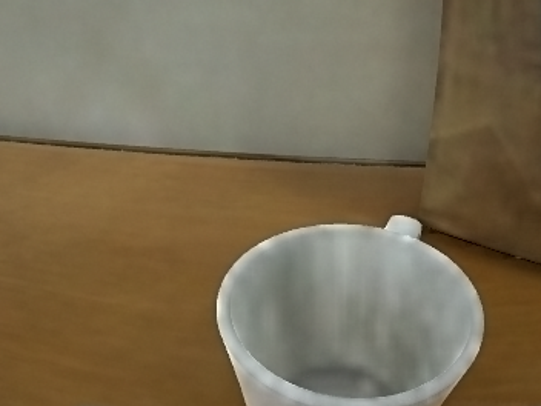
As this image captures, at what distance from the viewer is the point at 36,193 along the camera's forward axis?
39.8 cm

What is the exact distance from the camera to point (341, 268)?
21.3 centimetres

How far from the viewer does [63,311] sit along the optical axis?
0.282m

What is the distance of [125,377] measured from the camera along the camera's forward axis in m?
0.243

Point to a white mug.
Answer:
(363, 371)

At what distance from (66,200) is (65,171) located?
55 mm

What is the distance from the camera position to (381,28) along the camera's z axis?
1.289 feet

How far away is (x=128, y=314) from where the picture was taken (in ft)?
0.932

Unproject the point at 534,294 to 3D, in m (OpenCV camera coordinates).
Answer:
(0.173, 0.068, 0.288)

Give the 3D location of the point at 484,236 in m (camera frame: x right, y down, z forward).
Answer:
(0.153, 0.028, 0.325)

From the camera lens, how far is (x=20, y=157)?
17.90 inches

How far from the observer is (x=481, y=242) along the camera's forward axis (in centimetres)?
32.8
